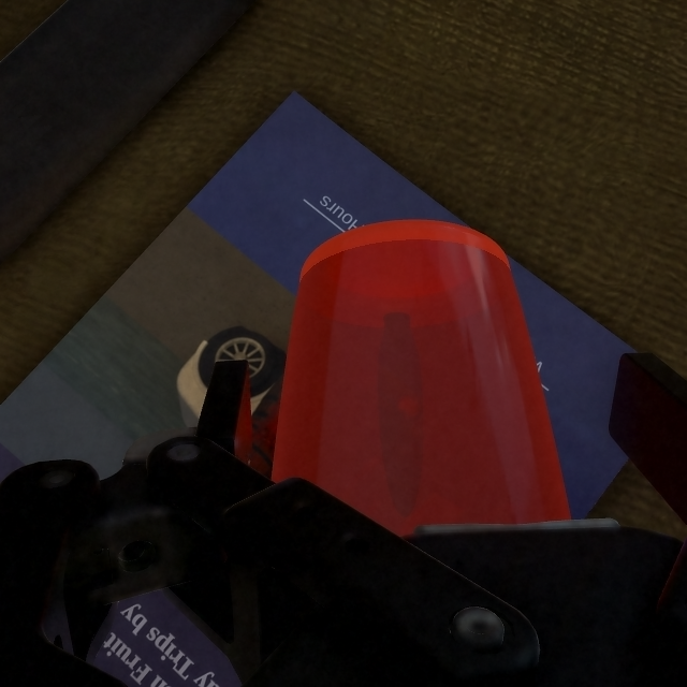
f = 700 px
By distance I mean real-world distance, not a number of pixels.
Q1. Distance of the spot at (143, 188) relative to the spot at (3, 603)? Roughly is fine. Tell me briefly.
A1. ~18 centimetres

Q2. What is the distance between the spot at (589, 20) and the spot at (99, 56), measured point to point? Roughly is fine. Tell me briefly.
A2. That's roughly 17 centimetres.

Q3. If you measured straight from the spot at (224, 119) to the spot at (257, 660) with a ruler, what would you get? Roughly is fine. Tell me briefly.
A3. It's about 19 centimetres.

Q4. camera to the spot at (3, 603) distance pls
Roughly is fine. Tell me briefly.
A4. Around 8 centimetres.

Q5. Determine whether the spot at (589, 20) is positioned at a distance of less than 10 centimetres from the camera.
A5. No

